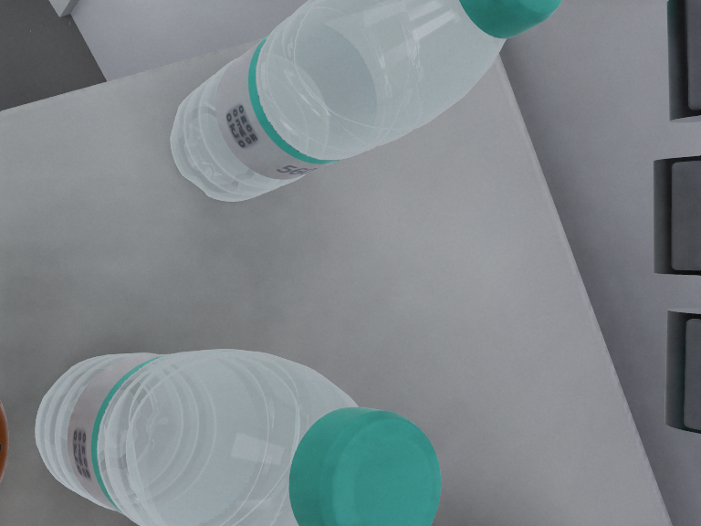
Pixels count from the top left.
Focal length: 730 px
camera to point [700, 196] longer than camera to point [123, 360]?
(A) No
(B) Yes
A
What depth does the camera see point [243, 115] at?
(A) 46.3 cm
(B) 30.0 cm
B
How much distance separates the camera from point [680, 420]?
(A) 9.0 cm
(B) 34.8 cm
(C) 17.7 cm
C
Looking at this photo, what's the depth of point [387, 426]?
(A) 42.4 cm
(B) 16.0 cm
(C) 9.9 cm
(D) 26.1 cm
B
distance camera point [355, 415]
(A) 50.4 cm
(B) 28.6 cm
(C) 9.2 cm
(D) 16.3 cm
D
